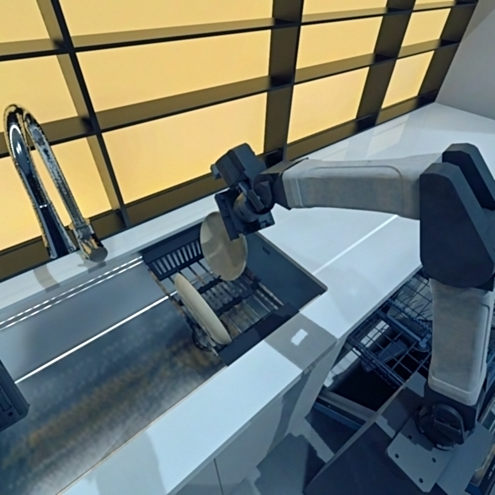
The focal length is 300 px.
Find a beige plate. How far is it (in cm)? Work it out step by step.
Position in the image: (199, 313)
Edges: (175, 278), (226, 344)
Span in pixels = √((226 - 175)² + (344 - 278)²) = 83 px
True span ≈ 17.6 cm
Depth = focal length · true span / span in pixels = 300 · 17.6 / 83 = 63.6 cm
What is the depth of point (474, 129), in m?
1.430
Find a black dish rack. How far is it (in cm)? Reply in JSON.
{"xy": [287, 312], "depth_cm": 70.8}
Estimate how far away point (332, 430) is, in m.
1.247
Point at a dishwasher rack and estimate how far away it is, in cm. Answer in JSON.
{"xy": [422, 341], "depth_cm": 94.6}
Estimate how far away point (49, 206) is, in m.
0.458
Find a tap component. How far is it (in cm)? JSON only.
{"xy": [97, 248], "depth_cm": 68.7}
